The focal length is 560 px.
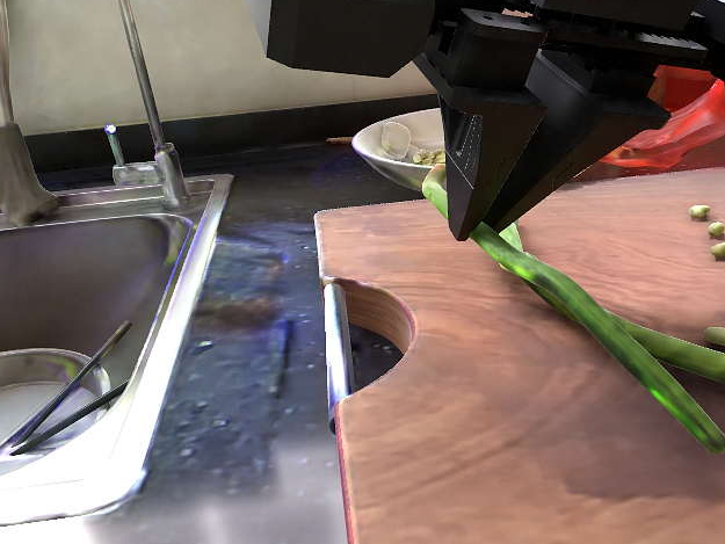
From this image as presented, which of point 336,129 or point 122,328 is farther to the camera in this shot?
point 336,129

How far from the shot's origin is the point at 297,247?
1.239 feet

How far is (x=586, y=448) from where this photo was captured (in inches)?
6.39

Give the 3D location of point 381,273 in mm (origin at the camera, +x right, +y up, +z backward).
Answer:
(9, -1, -278)

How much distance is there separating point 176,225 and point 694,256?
0.382 metres

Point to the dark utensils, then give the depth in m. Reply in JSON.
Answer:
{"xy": [19, 451], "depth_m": 0.415}

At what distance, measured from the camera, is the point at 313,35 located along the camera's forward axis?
0.442ft

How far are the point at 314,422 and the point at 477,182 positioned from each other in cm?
11.3

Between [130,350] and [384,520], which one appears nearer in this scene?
[384,520]

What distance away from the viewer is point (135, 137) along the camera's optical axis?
23.16 inches

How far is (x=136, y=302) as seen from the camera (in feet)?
1.702

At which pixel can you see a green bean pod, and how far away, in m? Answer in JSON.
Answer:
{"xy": [616, 336], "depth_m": 0.166}

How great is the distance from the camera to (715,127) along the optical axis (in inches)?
17.90

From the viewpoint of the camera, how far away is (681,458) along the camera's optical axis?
0.156 meters

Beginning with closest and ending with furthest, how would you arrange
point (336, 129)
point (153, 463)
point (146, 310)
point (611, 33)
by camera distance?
1. point (611, 33)
2. point (153, 463)
3. point (146, 310)
4. point (336, 129)

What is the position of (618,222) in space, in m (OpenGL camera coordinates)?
(0.142, 0.028, -0.312)

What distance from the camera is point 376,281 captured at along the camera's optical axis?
271 millimetres

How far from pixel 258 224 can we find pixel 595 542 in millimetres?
330

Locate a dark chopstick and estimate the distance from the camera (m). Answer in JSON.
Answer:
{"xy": [81, 375], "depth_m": 0.449}

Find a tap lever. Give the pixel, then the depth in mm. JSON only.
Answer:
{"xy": [132, 174], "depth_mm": 481}

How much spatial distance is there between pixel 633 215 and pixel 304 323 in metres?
0.195
